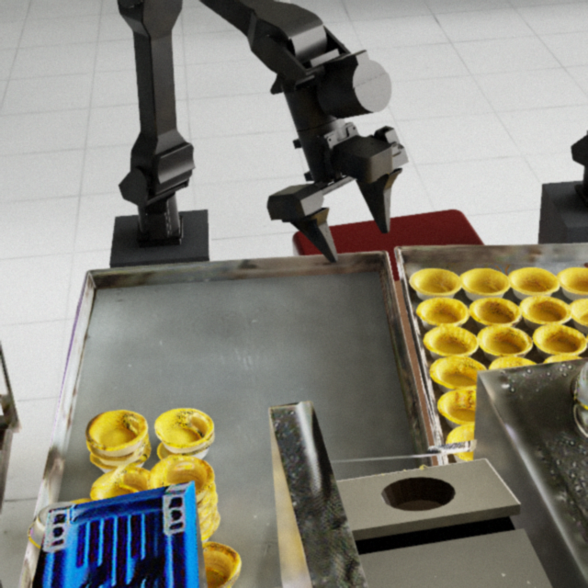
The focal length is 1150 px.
Prompt: Distance, the yellow tart shell at pixel column 431, row 318 to point column 243, row 274?
Response: about 0.27 metres

Prompt: Distance, point column 480, row 319 to point column 48, row 492?
Response: about 0.55 metres

Prompt: Distance, point column 456, row 307 to point column 216, row 331?
Response: about 0.30 metres

Prompt: Distance, point column 345, row 151 to point column 322, row 71?
Response: about 0.09 metres

Prompt: Ranking point column 48, row 492 and the yellow tart shell at pixel column 431, row 318 by distance from the camera, which comes out farther?
Response: the yellow tart shell at pixel column 431, row 318

Prompt: Is it point column 243, row 274 or point column 345, row 151 that's farther from the camera?
Response: point column 243, row 274

Prompt: From the viewpoint of this shot, is point column 216, row 331 under 0.8 metres away? (yes/no)
Response: no

Prompt: From where this photo was taken, how far away is point column 480, row 319?
Response: about 1.38 metres

